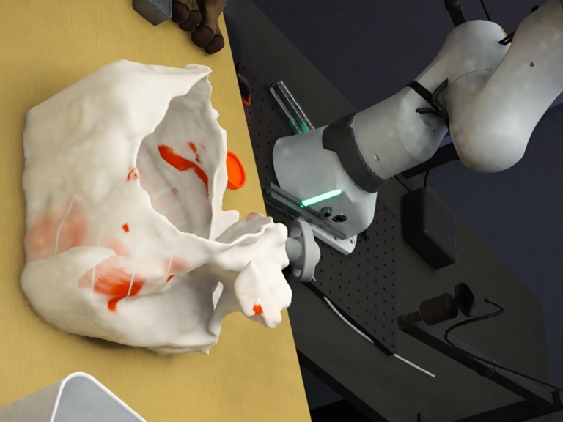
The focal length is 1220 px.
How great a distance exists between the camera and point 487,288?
246.3 cm

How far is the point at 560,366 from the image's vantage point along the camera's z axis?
306.4 cm

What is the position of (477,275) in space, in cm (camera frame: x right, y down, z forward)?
(39.2, 12.8, 244.3)

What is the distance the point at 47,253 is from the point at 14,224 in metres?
0.055

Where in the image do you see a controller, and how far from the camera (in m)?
(301, 265), 1.793 m

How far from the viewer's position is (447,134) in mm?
3345

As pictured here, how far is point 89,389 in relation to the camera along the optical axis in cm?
103.9

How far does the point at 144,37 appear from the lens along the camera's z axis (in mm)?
1599

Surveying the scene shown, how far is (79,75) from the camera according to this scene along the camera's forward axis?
1.449 meters

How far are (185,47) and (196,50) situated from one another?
2.6cm

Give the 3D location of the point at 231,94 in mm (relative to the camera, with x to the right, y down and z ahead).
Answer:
(-71, -165, 1737)

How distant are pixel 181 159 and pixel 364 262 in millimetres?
623

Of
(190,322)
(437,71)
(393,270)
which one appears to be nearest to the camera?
(190,322)

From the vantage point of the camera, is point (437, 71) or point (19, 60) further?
point (437, 71)

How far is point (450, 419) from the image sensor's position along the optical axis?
2.118m

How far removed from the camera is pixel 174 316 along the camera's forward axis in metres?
1.319

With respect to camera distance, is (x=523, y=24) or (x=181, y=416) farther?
(x=523, y=24)
